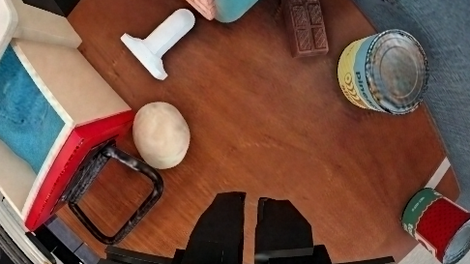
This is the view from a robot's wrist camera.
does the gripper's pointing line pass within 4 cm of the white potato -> No.
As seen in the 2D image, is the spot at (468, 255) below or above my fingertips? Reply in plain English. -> In the 2D image, the spot at (468, 255) is below the fingertips.
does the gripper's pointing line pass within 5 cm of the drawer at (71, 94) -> No.
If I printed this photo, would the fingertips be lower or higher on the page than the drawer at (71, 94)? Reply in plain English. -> The fingertips are lower in the photo.
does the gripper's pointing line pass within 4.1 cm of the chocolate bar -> No.
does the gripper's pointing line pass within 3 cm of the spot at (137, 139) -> No.
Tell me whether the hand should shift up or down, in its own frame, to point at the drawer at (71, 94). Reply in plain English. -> To aim directly at the drawer at (71, 94), the end effector must shift, in its own frame, up.
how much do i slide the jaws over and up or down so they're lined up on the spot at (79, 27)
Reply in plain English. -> The in-plane displacement between the gripper axis and the spot at (79, 27) amounts to 16.0 cm to the left and 10.0 cm up.
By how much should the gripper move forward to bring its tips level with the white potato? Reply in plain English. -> The white potato lies ahead of the gripper tips, along the gripper axis, by 6.7 cm.
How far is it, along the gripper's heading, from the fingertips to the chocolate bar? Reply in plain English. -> Moving straight along its axis, the tool tip reaches the level of the chocolate bar after 10.8 cm.
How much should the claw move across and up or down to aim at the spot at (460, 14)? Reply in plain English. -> To line the gripper up with the spot at (460, 14), it should move 13.7 cm to the right and 10.5 cm up.
